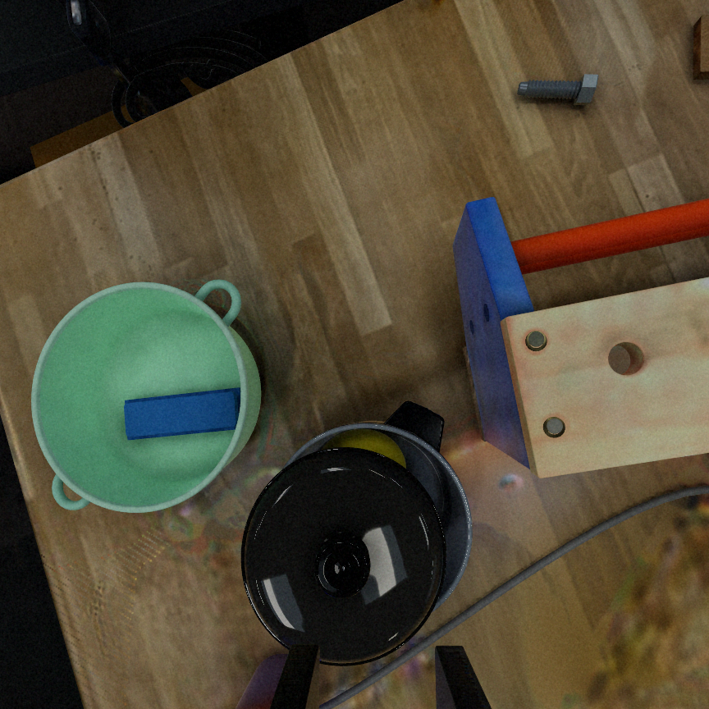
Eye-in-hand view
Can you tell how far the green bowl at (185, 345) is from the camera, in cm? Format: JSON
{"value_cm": 30.6}
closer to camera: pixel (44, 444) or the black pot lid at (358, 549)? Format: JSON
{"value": "black pot lid at (358, 549)"}
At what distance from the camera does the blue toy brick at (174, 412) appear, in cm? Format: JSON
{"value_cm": 28.7}
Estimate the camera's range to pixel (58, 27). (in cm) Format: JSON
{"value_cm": 33.7}
